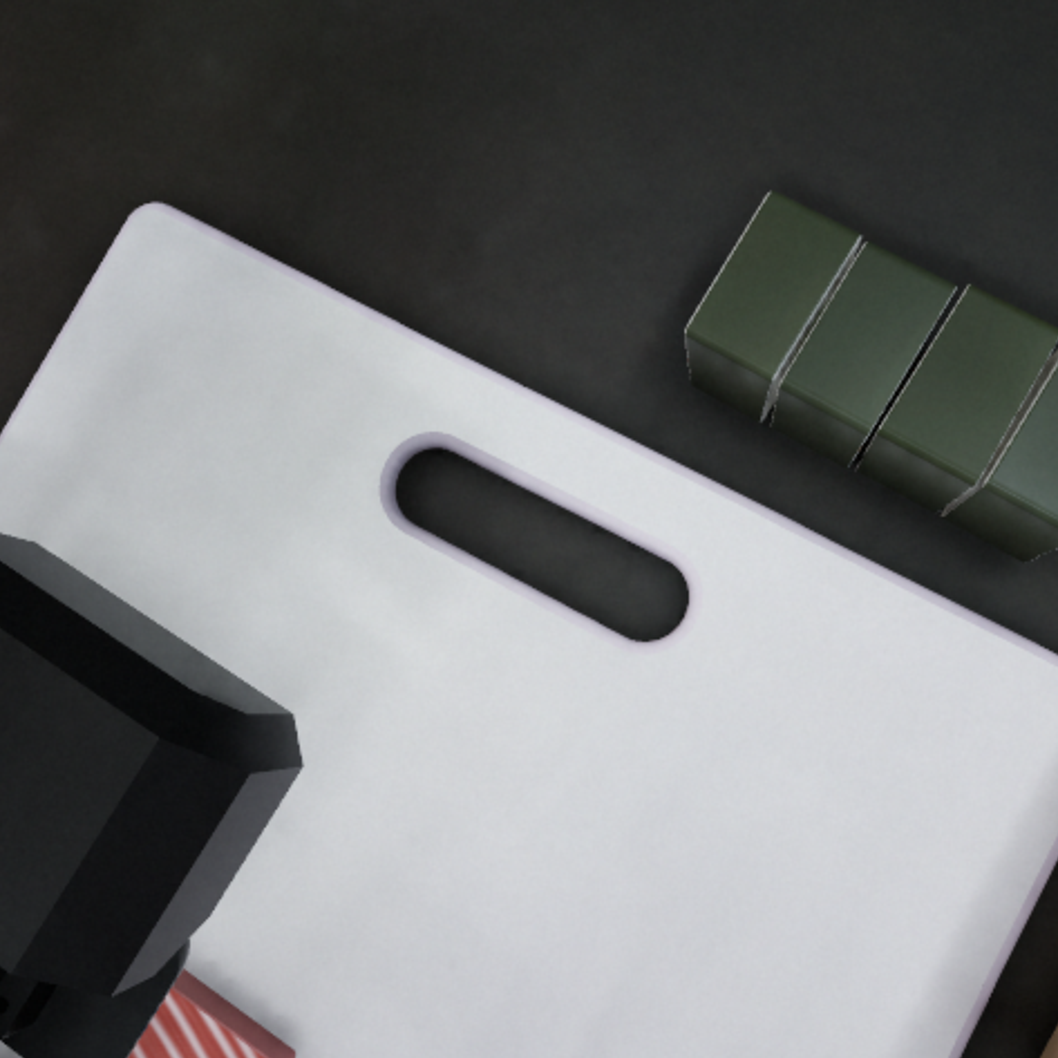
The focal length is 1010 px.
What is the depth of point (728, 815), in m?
0.228
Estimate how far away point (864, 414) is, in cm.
20.6
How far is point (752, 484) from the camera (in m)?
0.245
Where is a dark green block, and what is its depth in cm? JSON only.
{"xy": [938, 444], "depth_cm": 20.3}
